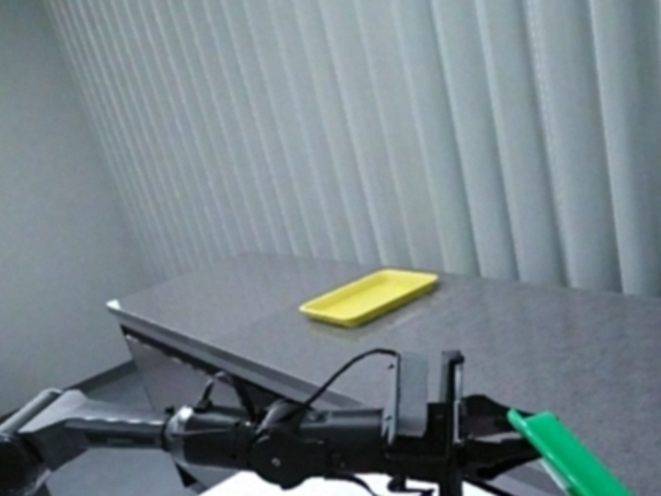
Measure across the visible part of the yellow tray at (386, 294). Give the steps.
Physical span ≈ 31.4 cm
Opposite edges: (319, 319), (424, 273)
Span in the image = √((424 - 319)² + (319 - 273)²) = 115 px
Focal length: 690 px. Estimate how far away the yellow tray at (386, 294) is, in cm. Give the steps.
Depth = focal length × physical span / span in the image = 690 × 31.4 / 115 = 188.4 cm
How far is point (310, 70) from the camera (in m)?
2.076
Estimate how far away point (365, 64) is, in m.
1.958
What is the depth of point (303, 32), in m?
2.030
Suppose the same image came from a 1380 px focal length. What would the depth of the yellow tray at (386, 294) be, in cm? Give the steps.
Depth = focal length × physical span / span in the image = 1380 × 31.4 / 115 = 376.8 cm
